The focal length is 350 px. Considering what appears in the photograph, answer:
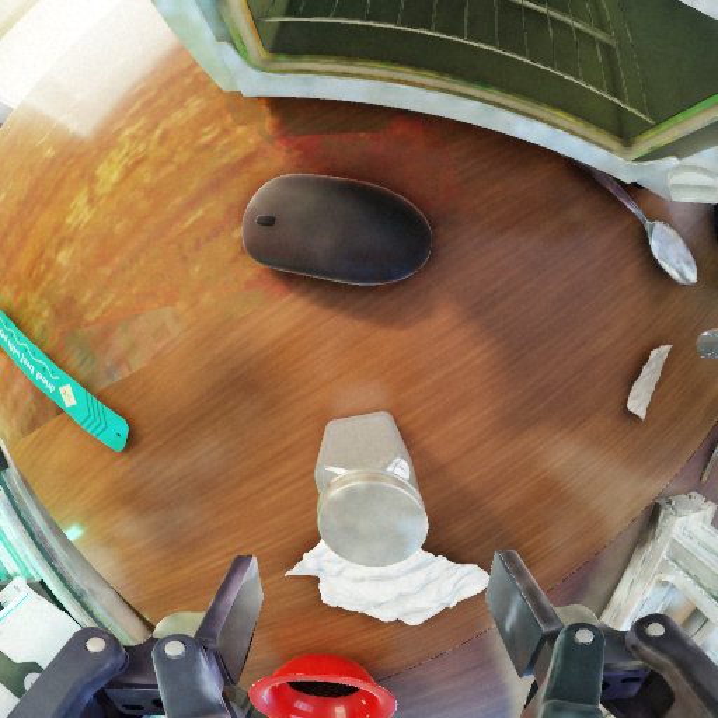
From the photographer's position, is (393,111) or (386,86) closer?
(386,86)

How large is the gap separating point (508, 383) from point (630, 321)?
12.4 cm

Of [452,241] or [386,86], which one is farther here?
[452,241]

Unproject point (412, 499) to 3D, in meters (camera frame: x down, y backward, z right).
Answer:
(0.055, -0.129, 0.021)

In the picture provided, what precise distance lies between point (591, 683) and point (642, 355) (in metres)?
0.281

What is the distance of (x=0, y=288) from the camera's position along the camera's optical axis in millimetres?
216

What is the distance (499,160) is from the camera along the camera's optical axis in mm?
210

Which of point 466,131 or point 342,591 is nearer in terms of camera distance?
point 466,131

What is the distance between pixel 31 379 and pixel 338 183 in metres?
0.305

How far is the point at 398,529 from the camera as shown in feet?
0.430

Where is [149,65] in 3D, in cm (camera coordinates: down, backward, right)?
(-25.5, -19.3, -18.2)

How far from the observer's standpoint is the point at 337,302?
8.79 inches

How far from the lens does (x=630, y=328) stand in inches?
8.91

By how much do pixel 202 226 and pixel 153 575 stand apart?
0.314 m

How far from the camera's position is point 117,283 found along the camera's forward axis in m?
0.219

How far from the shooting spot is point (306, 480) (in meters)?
0.240

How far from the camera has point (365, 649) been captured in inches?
10.51
